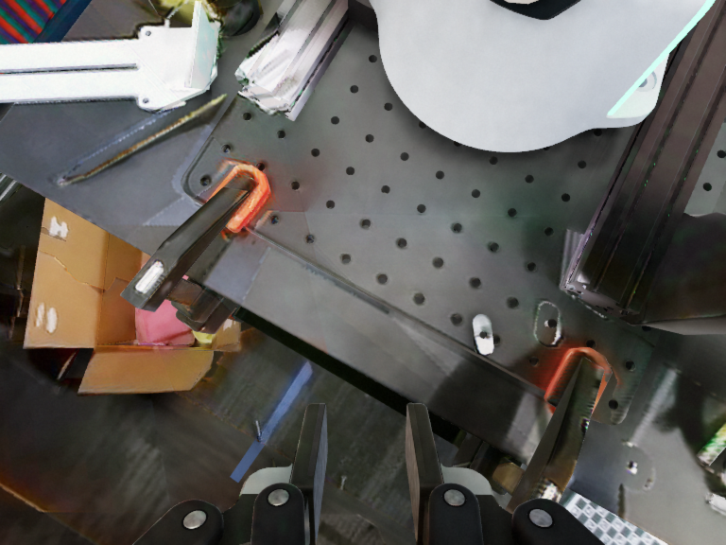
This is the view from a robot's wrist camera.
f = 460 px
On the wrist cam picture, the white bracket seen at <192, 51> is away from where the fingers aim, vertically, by 5.4 in up.
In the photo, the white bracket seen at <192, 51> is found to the left of the gripper.
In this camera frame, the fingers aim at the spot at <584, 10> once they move up.
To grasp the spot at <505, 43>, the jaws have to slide right.
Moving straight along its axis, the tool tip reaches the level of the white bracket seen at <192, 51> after 7.0 in.
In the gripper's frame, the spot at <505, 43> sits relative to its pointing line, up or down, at 5.1 in up.
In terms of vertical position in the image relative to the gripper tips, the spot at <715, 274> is further up.
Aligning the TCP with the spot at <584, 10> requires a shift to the right.
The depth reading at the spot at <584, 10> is 6.8 in.
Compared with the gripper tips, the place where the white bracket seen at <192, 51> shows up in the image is higher.
